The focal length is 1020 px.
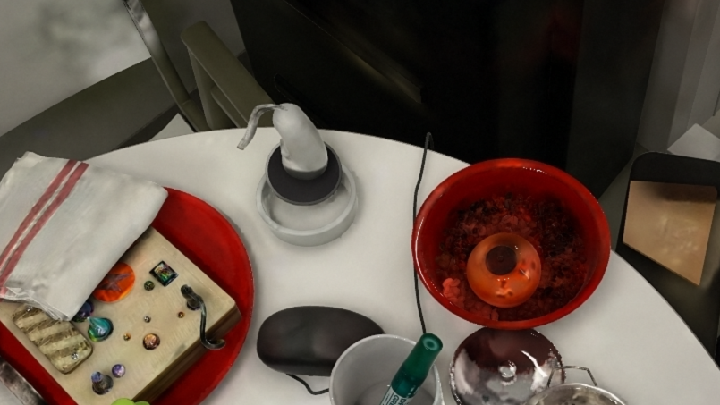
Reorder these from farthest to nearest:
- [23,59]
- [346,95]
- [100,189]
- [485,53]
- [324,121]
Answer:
[324,121] → [346,95] → [23,59] → [485,53] → [100,189]

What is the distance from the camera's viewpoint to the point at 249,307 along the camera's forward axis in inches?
34.80

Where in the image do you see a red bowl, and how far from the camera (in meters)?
(444, 210), 0.896 meters

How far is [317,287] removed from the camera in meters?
0.913

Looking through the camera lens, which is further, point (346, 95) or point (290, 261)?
point (346, 95)

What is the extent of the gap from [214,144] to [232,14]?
0.892m

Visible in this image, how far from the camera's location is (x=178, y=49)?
181.0cm

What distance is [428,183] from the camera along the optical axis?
3.137 ft

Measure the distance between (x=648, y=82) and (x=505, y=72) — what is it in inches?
20.48

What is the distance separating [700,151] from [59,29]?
1.054 meters

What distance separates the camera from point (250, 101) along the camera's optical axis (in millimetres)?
1198

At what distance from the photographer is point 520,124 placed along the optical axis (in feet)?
4.457

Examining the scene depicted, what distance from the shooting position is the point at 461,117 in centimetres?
132.5

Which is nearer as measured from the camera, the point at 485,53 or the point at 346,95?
the point at 485,53

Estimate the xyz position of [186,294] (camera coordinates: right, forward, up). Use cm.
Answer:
(-14.1, 82.9, -7.5)

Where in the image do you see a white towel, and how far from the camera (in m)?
(52, 225), 0.889 m

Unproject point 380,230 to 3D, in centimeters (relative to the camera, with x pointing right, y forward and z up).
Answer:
(1.9, 93.6, -2.5)

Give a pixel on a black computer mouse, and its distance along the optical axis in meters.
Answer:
(281, 341), 0.851 meters

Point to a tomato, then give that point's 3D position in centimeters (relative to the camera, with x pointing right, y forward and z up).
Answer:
[493, 259], at (10.9, 83.8, -4.7)

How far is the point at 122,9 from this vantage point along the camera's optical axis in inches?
54.05

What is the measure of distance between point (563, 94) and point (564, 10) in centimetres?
15.3
